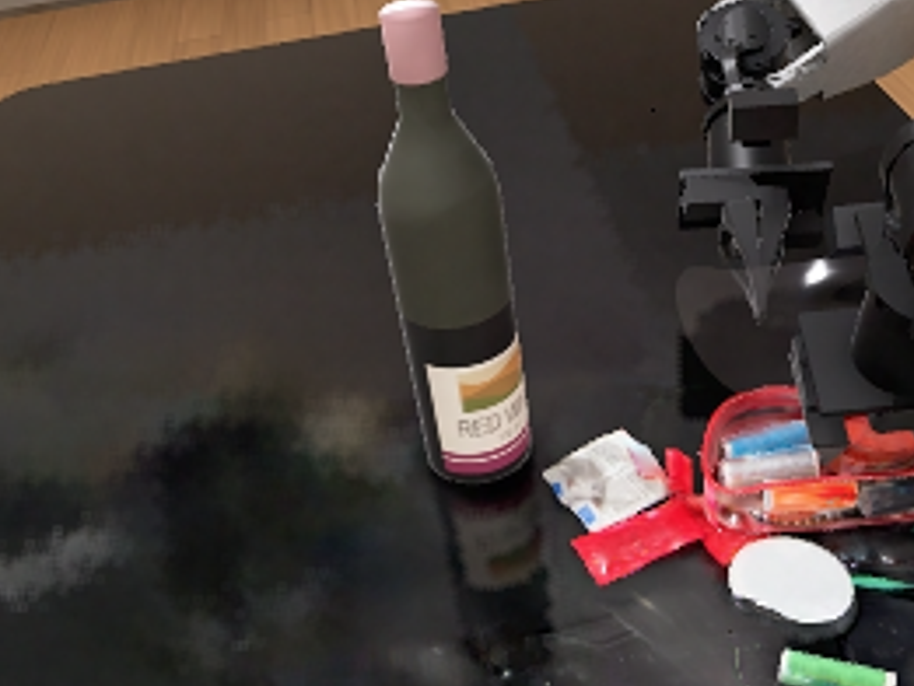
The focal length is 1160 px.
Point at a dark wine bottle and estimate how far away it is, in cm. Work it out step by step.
Location: (481, 362)
Endpoints: (396, 291), (511, 272)
Apparent size = √((511 - 396)² + (291 - 272)²) = 117 px
True size ≈ 6.6 cm
Distance = focal length × true size / apparent size = 1160 × 6.6 / 117 = 65.4 cm
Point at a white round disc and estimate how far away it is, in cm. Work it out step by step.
Location: (772, 568)
Endpoints: (729, 579), (850, 579)
Apparent size = 850 - 729 = 121 px
True size ≈ 6.6 cm
Distance = focal length × true size / apparent size = 1160 × 6.6 / 121 = 63.3 cm
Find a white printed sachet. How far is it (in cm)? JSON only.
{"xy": [621, 491], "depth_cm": 71.9}
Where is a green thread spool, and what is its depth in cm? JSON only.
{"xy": [845, 684], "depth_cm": 58.3}
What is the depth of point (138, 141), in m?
1.193
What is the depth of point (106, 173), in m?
1.146
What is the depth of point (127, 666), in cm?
66.4
